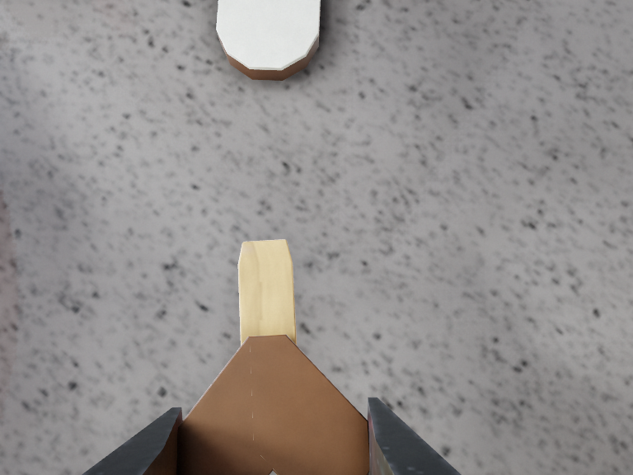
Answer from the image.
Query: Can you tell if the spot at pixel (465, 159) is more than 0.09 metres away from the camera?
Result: Yep.
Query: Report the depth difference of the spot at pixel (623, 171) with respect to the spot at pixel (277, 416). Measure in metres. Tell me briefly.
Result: Roughly 0.067 metres.
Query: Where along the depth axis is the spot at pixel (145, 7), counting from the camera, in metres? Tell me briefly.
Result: I'd say 0.178 metres.
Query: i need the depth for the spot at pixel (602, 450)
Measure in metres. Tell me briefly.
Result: Close to 0.156 metres.
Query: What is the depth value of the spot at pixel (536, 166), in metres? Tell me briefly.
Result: I'd estimate 0.169 metres.
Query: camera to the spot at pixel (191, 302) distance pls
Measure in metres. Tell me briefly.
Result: It's 0.163 metres away.
